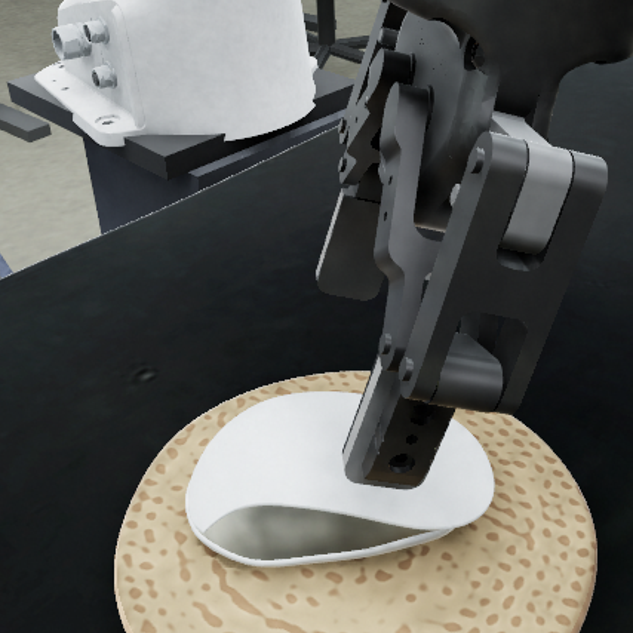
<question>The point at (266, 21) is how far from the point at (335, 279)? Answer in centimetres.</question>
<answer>30.2 centimetres.</answer>
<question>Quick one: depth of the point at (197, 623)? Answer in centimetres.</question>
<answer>27.1 centimetres.</answer>
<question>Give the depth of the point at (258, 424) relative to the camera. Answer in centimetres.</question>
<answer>29.3 centimetres.</answer>
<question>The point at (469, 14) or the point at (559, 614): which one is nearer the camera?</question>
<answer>The point at (469, 14).</answer>
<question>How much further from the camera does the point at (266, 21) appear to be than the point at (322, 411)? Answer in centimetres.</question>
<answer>25.8 centimetres.</answer>
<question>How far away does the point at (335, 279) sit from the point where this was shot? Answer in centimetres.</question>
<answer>30.7 centimetres.</answer>
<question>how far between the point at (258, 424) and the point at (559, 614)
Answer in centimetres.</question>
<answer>10.7 centimetres.</answer>
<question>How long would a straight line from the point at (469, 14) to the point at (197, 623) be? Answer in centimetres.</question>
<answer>18.9 centimetres.</answer>
